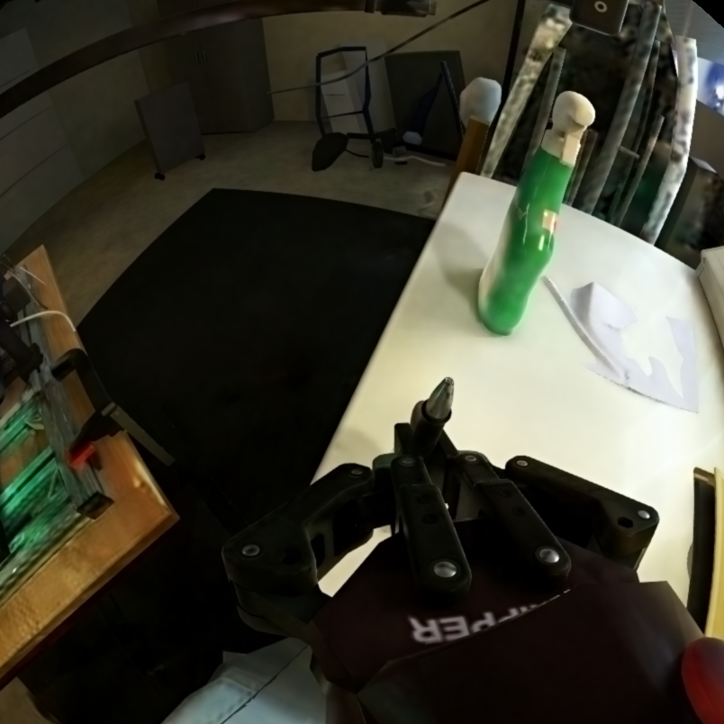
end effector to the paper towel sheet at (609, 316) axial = 9.6 inches
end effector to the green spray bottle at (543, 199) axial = 5.9 inches
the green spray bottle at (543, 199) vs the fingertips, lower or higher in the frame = higher
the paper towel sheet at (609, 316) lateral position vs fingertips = right: 12.2 inches
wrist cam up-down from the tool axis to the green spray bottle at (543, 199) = up: 6.3 inches
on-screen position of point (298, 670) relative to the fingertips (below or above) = below
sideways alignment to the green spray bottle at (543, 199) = right: 5.7 inches
